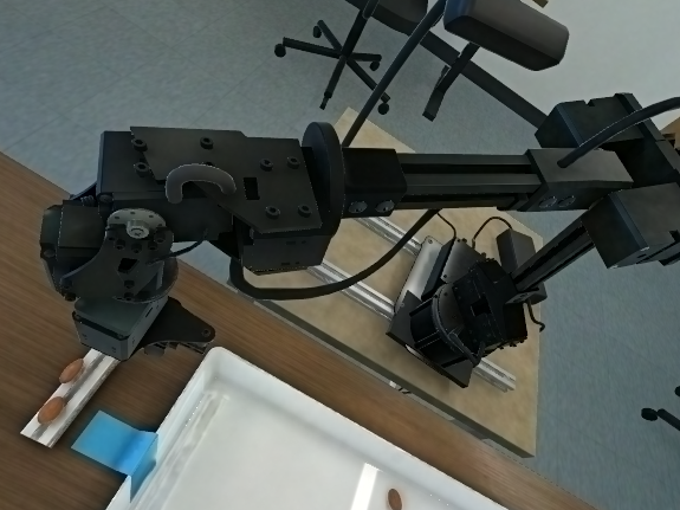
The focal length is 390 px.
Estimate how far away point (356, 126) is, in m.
0.52
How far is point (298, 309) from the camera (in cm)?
51.5
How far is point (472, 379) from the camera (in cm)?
57.6
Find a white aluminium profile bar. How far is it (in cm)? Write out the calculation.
Pixel: (94, 378)
Opposite edges: (59, 388), (82, 406)
Size in pixels = sqrt((82 - 59)**2 + (406 - 388)**2) = 29 px
Physical size ~ 2.2 cm
Depth = focal length * physical size / size in pixels = 390 * 2.2 / 29 = 29.6 cm
